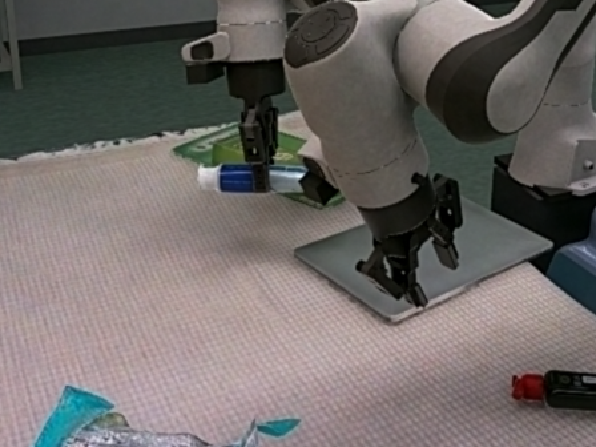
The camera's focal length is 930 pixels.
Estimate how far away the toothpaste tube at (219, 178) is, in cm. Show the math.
True size ≈ 7.4 cm
Endpoints: (197, 178), (252, 178)
Size in pixels = 252 - 197 = 55 px
Depth = focal length × true size / size in pixels = 930 × 7.4 / 55 = 125.1 cm
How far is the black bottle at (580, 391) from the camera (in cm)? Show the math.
True size ≈ 4.2 cm
Endpoints: (579, 410), (582, 372)
Size in pixels = √((582 - 579)² + (410 - 372)²) = 38 px
Depth = focal length × true size / size in pixels = 930 × 4.2 / 38 = 102.8 cm
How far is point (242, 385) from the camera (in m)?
1.01
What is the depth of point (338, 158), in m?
0.81
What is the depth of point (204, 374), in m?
1.03
